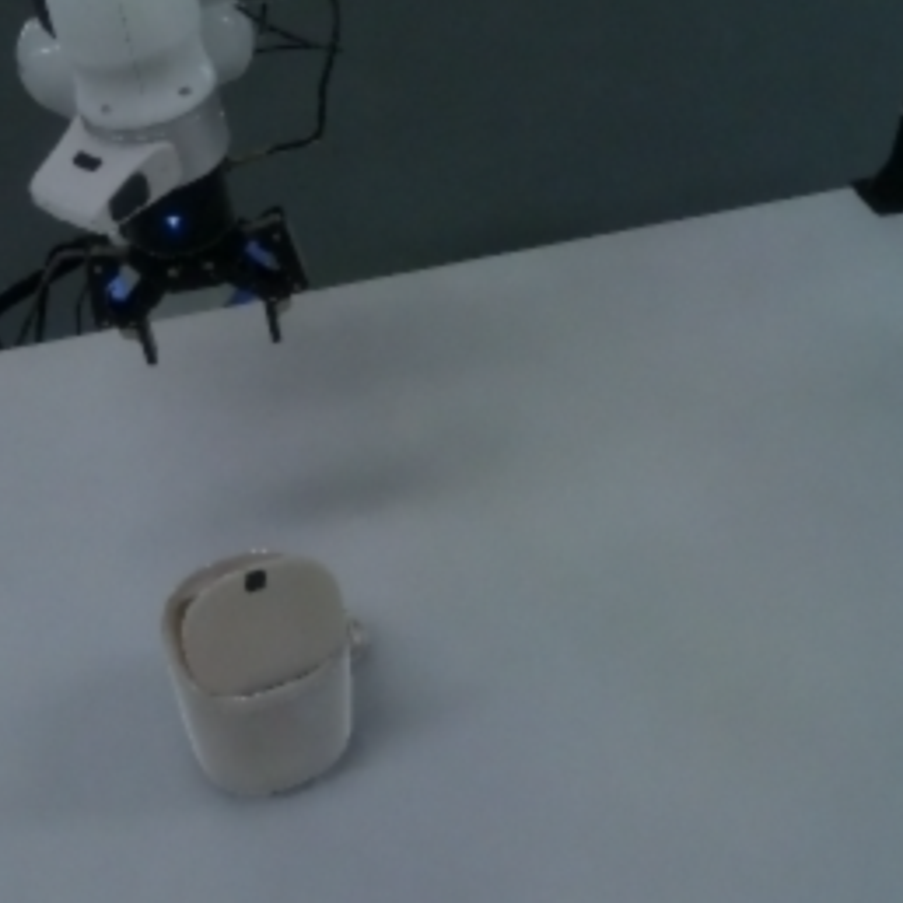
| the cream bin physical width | 0.129 meters |
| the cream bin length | 0.181 meters |
